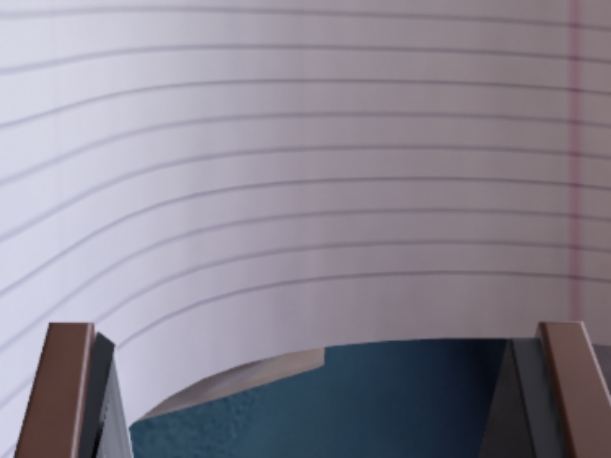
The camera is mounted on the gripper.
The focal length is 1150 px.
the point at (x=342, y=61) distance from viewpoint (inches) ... 10.8
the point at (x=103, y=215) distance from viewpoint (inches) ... 8.4
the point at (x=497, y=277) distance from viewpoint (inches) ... 11.6
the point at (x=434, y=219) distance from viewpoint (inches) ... 11.4
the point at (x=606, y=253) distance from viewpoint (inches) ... 11.7
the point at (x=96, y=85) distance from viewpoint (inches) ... 8.2
